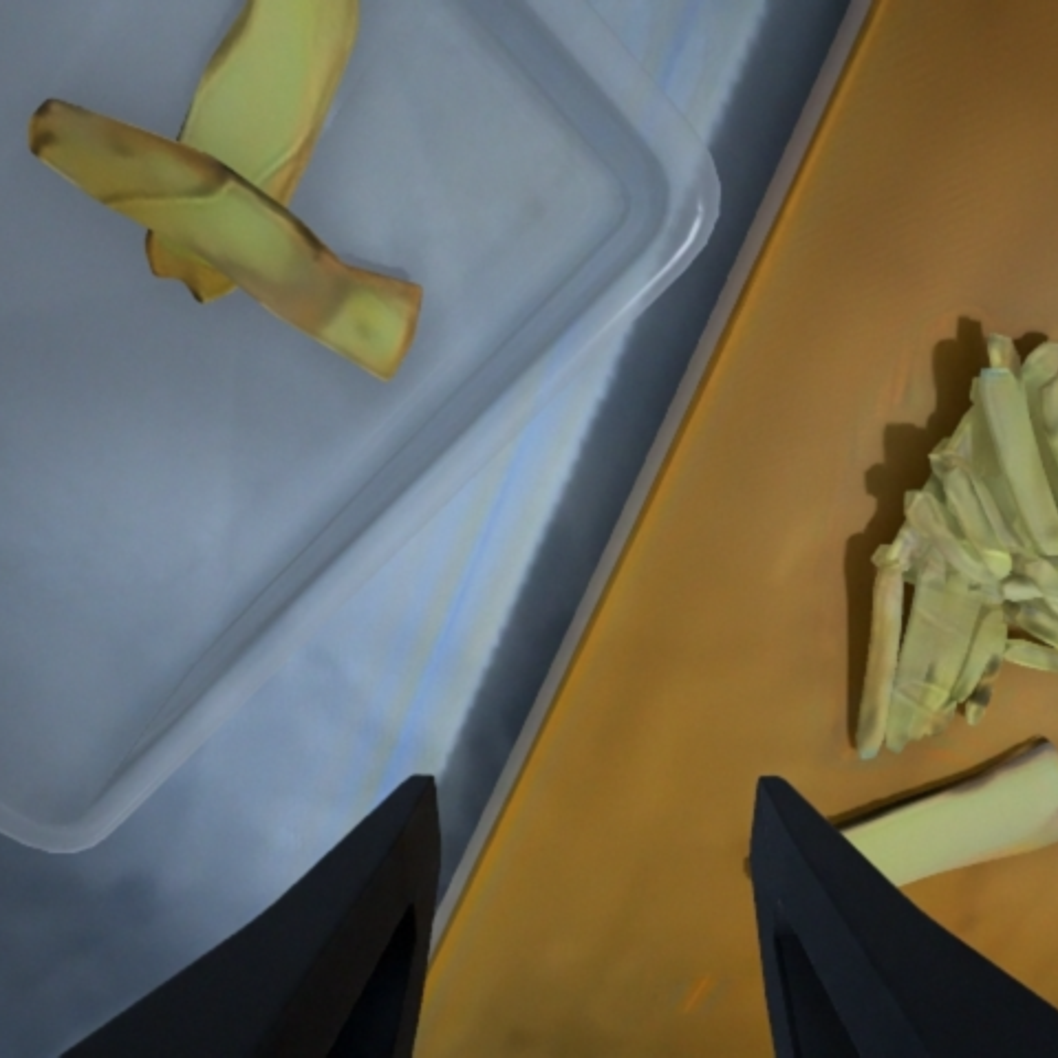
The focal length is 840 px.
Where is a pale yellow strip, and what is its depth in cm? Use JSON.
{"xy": [1030, 505], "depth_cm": 16.0}
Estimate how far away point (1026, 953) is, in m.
0.22
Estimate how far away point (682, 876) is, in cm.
21.2
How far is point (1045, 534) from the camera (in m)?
0.16
